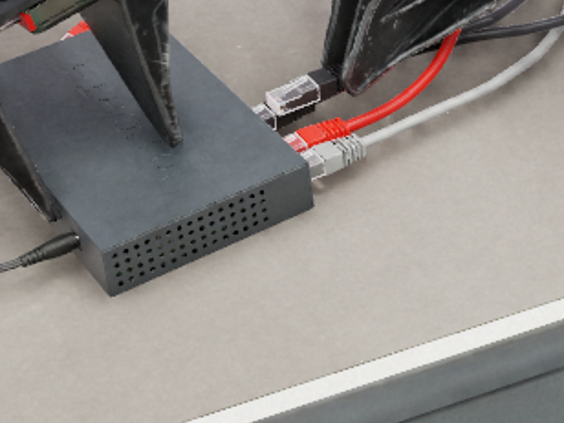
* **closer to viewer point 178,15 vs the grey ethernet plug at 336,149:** the grey ethernet plug at 336,149
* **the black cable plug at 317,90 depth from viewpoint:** 0.856 metres
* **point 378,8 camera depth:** 0.843 metres
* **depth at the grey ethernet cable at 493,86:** 0.879 metres
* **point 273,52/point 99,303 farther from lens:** point 273,52
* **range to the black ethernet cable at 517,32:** 0.898 metres
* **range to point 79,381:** 0.767 metres
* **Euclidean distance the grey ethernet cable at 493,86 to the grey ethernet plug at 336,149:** 0.090 metres
